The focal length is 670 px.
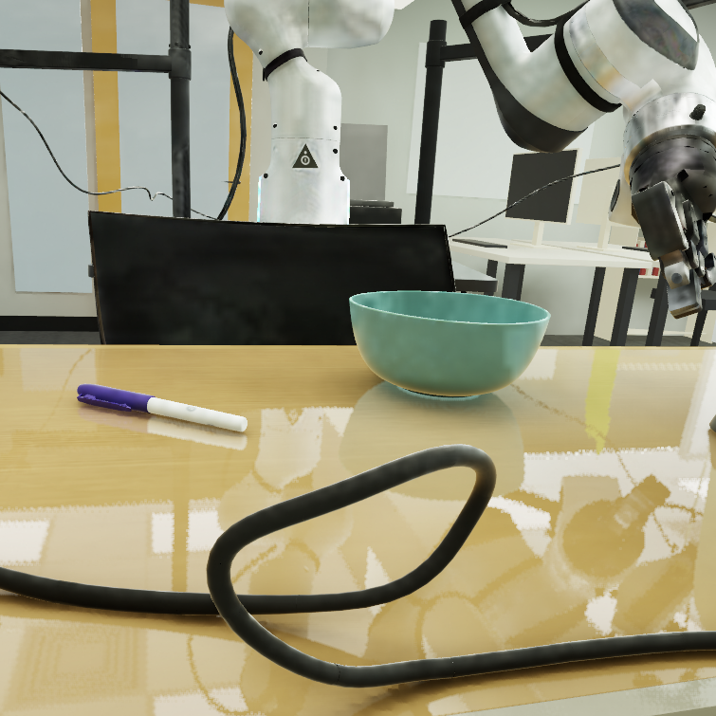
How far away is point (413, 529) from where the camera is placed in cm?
33.3

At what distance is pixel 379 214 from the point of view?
69.97 inches

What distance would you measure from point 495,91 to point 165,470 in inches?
22.03

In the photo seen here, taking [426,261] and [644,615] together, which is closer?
[644,615]

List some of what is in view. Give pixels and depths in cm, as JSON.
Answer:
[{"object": "teal bowl", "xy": [502, 344], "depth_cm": 51.8}, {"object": "black power cord", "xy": [301, 507], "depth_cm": 16.3}]

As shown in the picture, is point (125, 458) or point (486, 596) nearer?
point (486, 596)

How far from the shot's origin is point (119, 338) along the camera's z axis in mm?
691

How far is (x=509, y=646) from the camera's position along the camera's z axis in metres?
0.248

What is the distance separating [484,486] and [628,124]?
591 millimetres

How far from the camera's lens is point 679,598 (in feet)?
0.955

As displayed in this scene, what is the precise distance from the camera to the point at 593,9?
656mm

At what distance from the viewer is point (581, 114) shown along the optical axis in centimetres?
70.1

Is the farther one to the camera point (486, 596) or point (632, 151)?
point (632, 151)

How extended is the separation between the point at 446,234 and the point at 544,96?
0.743ft

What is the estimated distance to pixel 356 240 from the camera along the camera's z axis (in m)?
0.863

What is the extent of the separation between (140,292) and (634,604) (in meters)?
0.583

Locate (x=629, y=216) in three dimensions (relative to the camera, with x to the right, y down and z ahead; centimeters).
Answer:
(28.3, -14.7, 72.9)

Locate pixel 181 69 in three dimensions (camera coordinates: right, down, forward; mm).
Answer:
(-323, -524, 1238)
